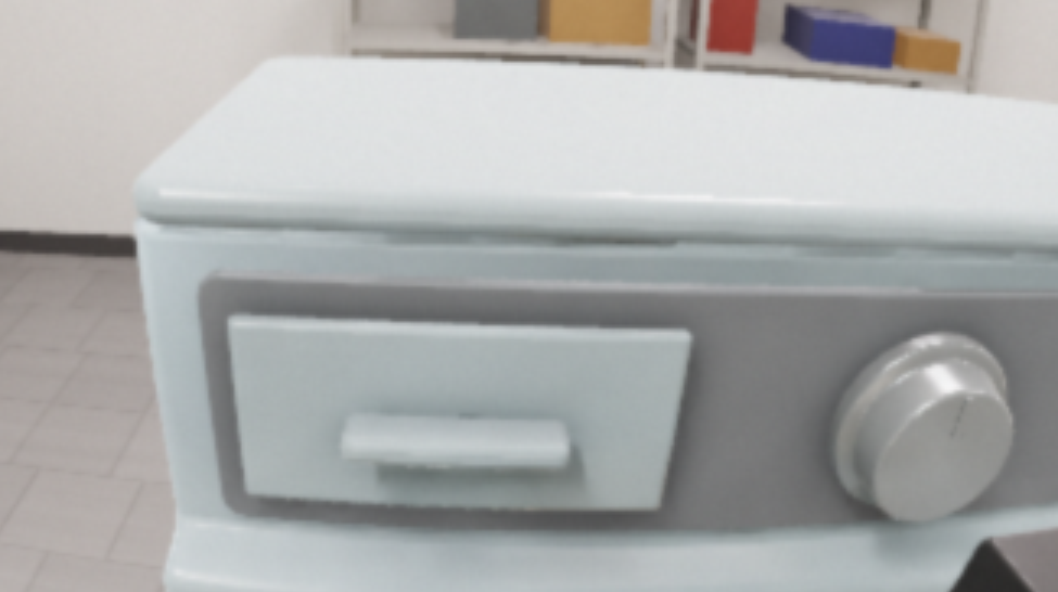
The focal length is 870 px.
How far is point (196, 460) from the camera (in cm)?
20.7
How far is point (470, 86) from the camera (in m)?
0.266
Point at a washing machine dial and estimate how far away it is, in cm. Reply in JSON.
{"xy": [952, 434], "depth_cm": 17.0}
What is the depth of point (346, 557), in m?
0.208
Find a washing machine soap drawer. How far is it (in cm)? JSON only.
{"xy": [450, 395], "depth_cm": 18.7}
